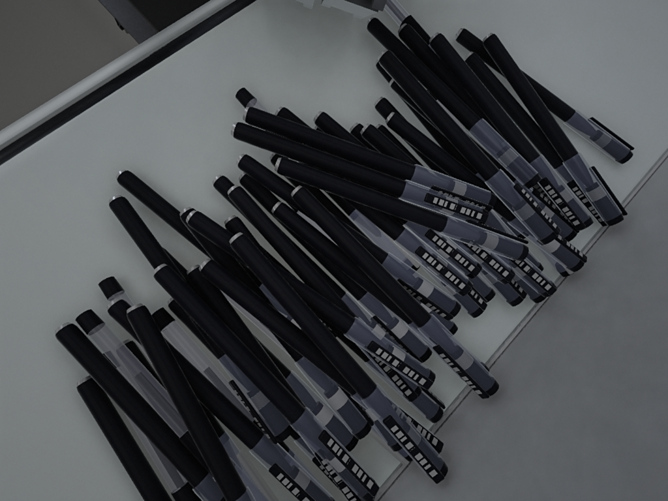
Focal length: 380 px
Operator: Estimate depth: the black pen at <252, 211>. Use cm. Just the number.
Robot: 20.2
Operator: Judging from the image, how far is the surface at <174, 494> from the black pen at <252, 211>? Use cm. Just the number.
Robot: 14.4
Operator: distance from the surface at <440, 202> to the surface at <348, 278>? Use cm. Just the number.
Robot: 6.7
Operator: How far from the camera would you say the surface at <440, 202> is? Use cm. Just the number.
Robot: 20.8
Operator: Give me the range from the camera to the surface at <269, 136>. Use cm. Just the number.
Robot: 20.1
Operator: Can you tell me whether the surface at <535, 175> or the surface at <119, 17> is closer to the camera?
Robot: surface at <535, 175>
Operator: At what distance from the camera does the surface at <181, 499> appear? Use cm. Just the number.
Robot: 18.0
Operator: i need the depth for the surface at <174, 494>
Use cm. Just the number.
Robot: 18.1
